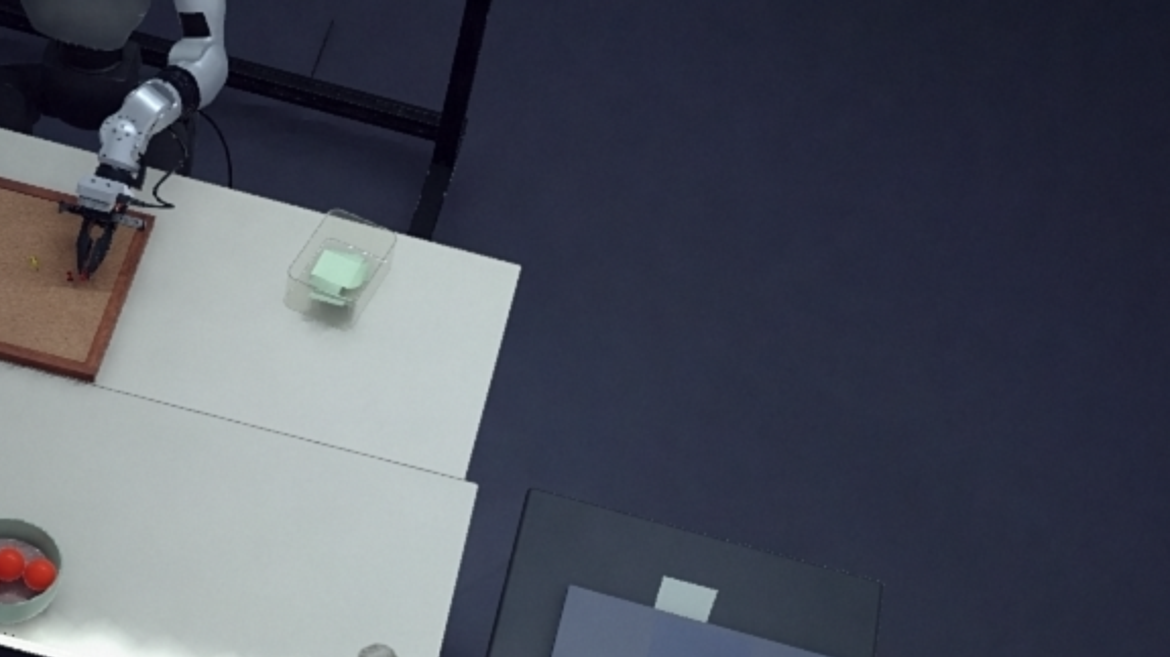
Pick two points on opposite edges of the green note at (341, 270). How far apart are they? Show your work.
Real span ~ 6.5 cm
Opposite edges: (317, 263), (364, 277)
Span in the image = sqrt((364 - 317)**2 + (277 - 263)**2) = 49 px
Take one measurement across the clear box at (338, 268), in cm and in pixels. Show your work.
Real span ~ 11.2 cm
Opposite edges: (304, 246), (376, 292)
Span in the image = sqrt((376 - 304)**2 + (292 - 246)**2) = 85 px
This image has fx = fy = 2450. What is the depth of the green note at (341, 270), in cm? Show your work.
Depth = focal length * real span / span in the image = 2450 * 6.5 / 49 = 325.0 cm
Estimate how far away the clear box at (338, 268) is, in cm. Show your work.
Depth = focal length * real span / span in the image = 2450 * 11.2 / 85 = 322.8 cm
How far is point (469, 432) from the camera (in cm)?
311.1
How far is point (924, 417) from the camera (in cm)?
437.7
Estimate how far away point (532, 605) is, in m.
3.169
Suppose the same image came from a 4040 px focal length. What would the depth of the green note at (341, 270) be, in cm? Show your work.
Depth = focal length * real span / span in the image = 4040 * 6.5 / 49 = 535.9 cm
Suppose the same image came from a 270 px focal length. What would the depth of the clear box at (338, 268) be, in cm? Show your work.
Depth = focal length * real span / span in the image = 270 * 11.2 / 85 = 35.6 cm
